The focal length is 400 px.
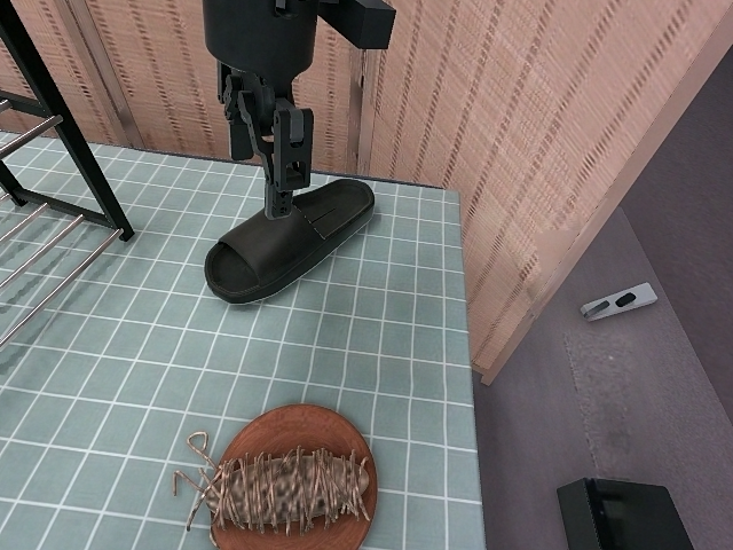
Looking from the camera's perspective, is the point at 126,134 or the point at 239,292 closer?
the point at 239,292

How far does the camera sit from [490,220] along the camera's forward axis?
2.680 ft

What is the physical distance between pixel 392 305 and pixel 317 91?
0.449 metres

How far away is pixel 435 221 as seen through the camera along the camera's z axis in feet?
2.005

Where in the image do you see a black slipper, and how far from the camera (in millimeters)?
(296, 248), 493 millimeters

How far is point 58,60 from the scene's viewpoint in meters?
0.645

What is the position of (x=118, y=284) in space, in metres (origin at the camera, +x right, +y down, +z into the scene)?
(-0.312, 0.012, 0.497)

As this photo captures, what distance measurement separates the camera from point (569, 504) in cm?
101.1

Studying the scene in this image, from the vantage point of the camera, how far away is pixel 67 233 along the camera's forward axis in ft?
1.687

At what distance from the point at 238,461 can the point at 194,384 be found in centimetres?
10.6

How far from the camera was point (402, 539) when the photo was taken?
0.356m

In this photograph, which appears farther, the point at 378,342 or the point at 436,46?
the point at 436,46

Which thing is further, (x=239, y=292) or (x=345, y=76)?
(x=345, y=76)

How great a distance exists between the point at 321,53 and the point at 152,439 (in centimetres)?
62.3

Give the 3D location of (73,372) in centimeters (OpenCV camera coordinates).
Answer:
(-31.5, 10.5, 42.5)

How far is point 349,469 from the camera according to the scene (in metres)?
0.361

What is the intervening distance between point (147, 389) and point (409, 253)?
1.189 feet

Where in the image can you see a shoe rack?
(68, 131)

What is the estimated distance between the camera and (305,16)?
0.827ft

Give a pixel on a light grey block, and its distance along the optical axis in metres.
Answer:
[640, 299], 1.478 metres
